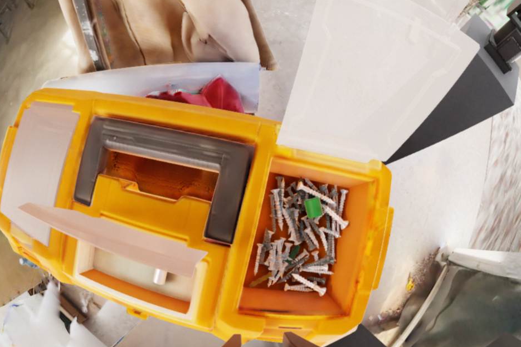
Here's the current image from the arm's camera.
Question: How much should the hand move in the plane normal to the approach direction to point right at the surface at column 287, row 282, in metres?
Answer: 0.038 m right; 0.025 m down

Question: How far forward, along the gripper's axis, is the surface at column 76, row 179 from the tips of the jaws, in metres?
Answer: Roughly 0.090 m

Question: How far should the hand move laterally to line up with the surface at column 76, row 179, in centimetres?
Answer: 16.4 cm left

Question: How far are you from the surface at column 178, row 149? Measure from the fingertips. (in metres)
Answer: Roughly 0.147 m

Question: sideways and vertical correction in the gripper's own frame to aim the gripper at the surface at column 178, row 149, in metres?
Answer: 0.060 m left; 0.104 m up

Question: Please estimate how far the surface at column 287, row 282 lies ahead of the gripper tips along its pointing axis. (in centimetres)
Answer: Roughly 11.4 cm

